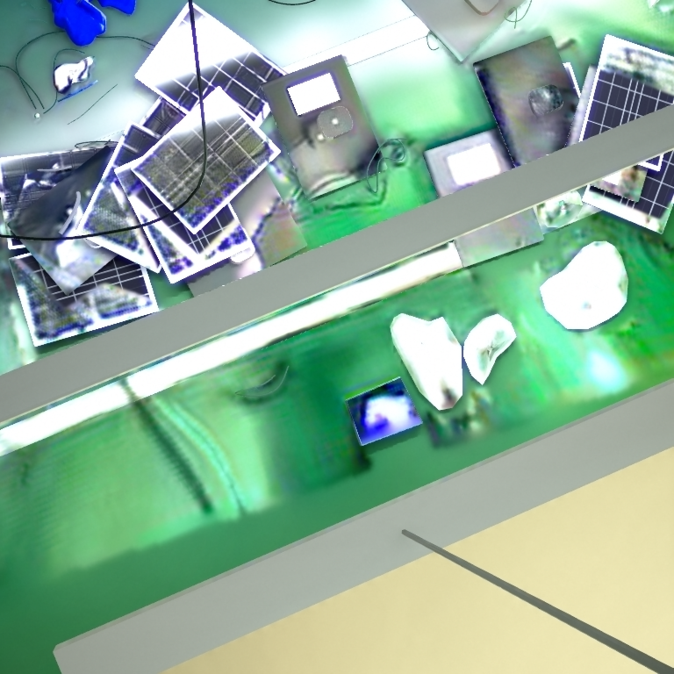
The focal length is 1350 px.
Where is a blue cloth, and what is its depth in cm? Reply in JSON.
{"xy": [66, 17], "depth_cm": 243.9}
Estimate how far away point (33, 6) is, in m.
2.48
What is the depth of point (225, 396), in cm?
247.9
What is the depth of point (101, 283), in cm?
245.6
